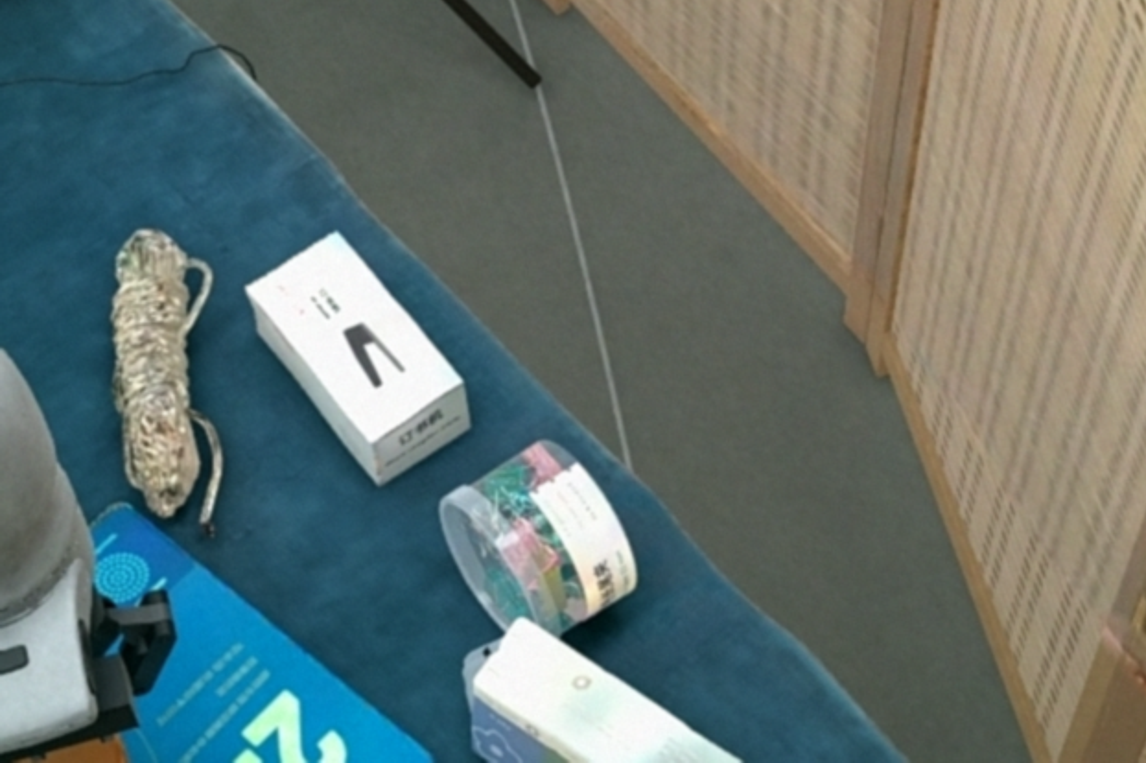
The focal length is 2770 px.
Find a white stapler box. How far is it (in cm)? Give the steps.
Location: (395, 397)
Opposite edges: (287, 261), (433, 451)
Apparent span = √((433 - 287)² + (451 - 261)²) = 240 px
Physical span ≈ 13.6 cm
Distance from the camera = focal length · physical span / apparent span = 2770 · 13.6 / 240 = 157.0 cm
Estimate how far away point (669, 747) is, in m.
1.403
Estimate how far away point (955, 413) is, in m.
2.251
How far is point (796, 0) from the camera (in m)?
2.238
